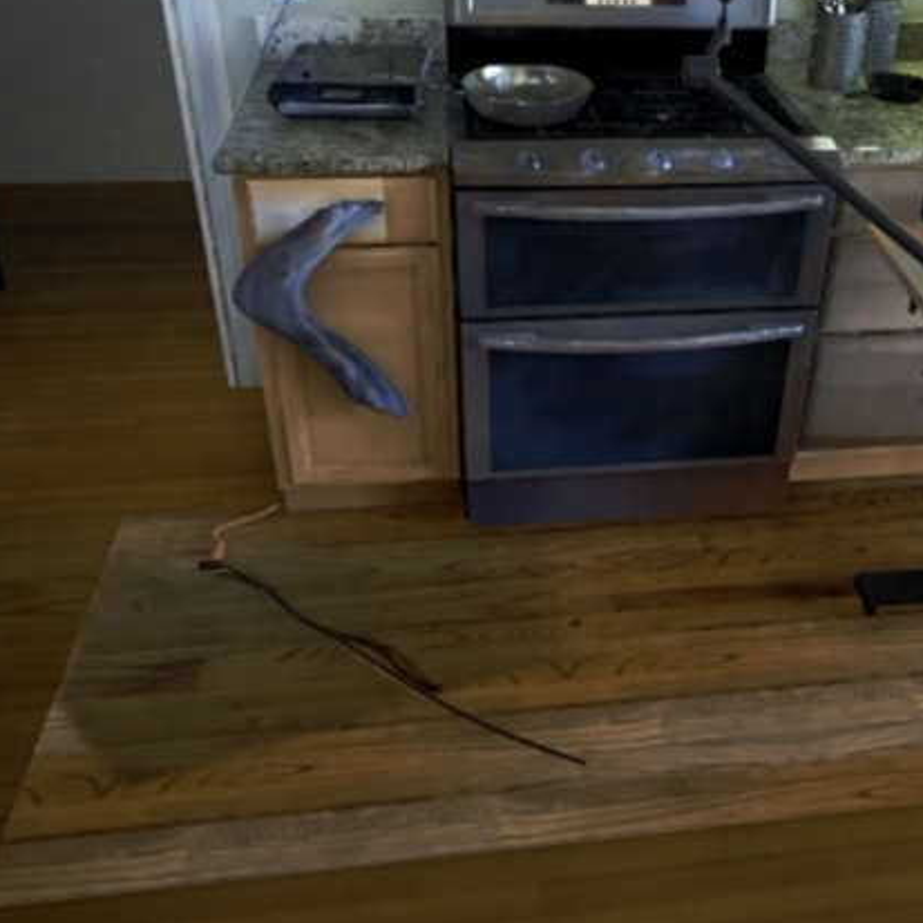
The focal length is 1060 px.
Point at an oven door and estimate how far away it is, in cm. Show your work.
Location: (691, 358)
Edge pixels: (462, 399), (806, 386)
Span in the image = √((806 - 462)² + (399 - 386)²) = 344 px
Real span ≈ 75.5 cm
Depth = focal length × real span / span in the image = 1060 × 75.5 / 344 = 232.6 cm
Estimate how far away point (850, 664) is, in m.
2.17
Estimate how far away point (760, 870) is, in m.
1.77
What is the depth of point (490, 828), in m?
1.82
